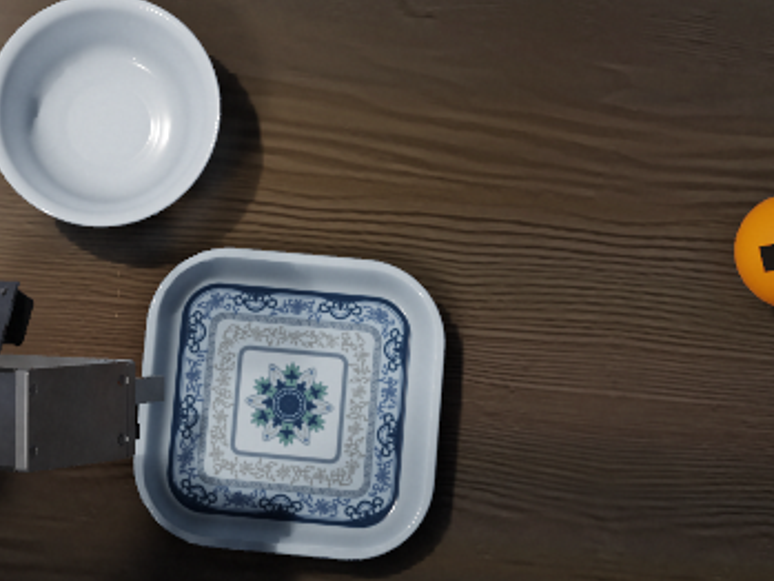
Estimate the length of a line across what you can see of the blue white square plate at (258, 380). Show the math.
Real size: about 15.0 cm
Edge pixels: (276, 554), (303, 255)
Size in pixels = sqrt((303 - 276)^2 + (554 - 255)^2) = 300 px
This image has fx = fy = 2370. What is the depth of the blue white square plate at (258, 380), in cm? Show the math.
Depth = focal length * real size / size in pixels = 2370 * 15.0 / 300 = 118.5 cm
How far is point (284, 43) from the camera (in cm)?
124.0
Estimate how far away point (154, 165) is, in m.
1.22
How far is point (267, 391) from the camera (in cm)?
120.6
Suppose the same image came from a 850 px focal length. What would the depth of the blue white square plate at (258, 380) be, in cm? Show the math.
Depth = focal length * real size / size in pixels = 850 * 15.0 / 300 = 42.5 cm
